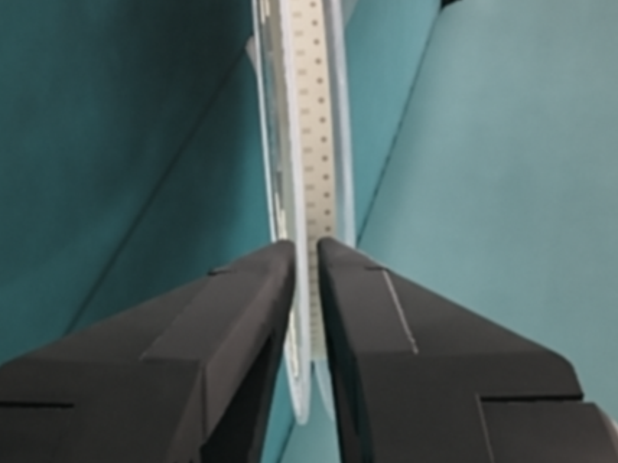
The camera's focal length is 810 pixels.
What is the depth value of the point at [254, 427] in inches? 5.2
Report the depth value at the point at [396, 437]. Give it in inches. 3.2
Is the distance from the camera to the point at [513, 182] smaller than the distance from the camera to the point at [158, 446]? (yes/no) no
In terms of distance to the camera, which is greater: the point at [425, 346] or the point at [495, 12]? point at [495, 12]
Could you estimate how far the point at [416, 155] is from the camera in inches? 24.2
